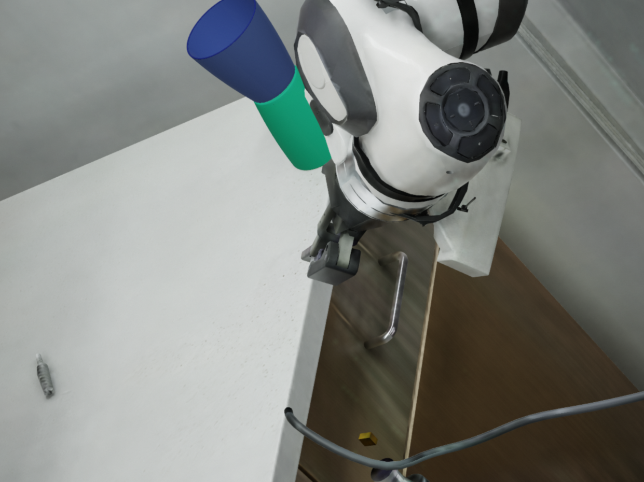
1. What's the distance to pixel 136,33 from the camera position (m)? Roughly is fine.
2.5 metres
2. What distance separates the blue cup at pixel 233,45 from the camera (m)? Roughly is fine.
2.2 metres
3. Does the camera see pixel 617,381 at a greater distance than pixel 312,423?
Yes
